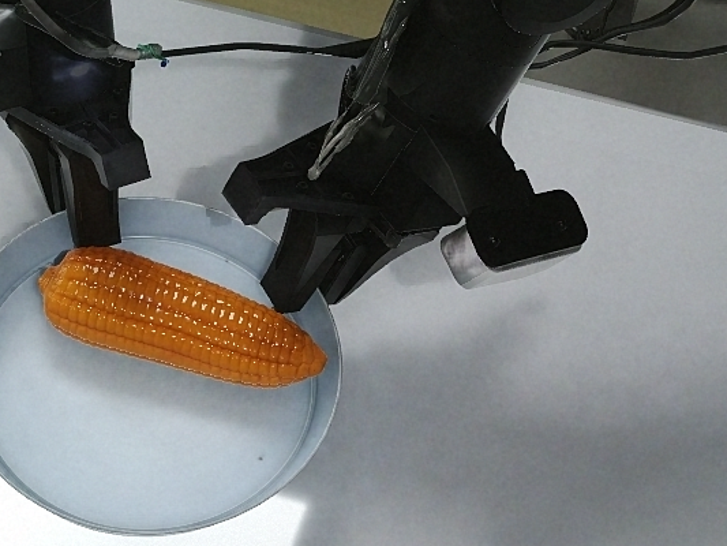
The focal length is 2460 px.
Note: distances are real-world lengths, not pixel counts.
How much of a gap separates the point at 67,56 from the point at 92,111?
2.6cm

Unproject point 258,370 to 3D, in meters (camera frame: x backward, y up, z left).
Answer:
(-1.114, -0.044, 0.048)

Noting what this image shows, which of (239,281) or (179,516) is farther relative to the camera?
(239,281)

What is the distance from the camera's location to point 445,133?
41.75 inches

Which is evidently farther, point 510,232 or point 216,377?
point 216,377

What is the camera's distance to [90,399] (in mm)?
1128

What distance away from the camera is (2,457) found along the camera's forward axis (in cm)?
110.7

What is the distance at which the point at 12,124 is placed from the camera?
114.2 cm

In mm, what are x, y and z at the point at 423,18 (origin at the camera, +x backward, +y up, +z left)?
(-1039, 107, -25)

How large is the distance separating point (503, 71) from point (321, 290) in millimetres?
165

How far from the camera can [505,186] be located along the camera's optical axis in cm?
106.4

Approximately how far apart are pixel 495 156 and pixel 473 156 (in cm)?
1.3

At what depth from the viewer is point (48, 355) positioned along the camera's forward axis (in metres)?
1.139

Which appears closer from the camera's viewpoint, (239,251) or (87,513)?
(87,513)

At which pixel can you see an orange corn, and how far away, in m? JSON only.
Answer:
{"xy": [214, 329], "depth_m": 1.111}

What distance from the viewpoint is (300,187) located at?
3.509 feet

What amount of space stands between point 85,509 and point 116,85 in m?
0.191

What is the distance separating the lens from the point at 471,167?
1.055 meters
